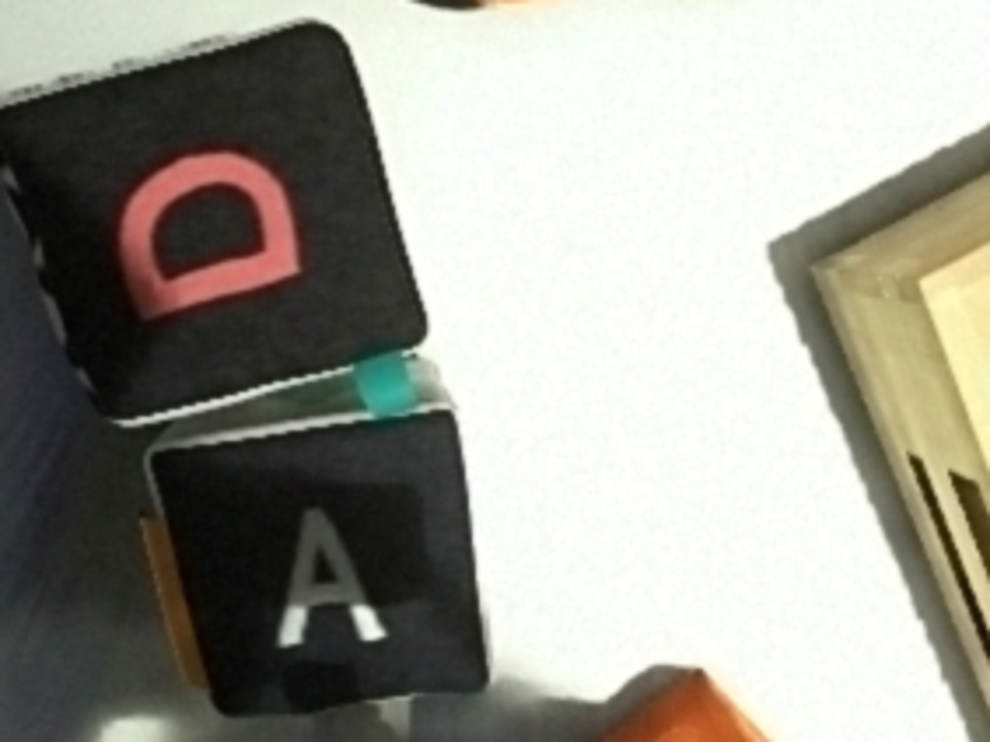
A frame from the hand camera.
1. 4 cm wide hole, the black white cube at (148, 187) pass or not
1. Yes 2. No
2
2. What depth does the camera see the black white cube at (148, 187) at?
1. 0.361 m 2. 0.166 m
2
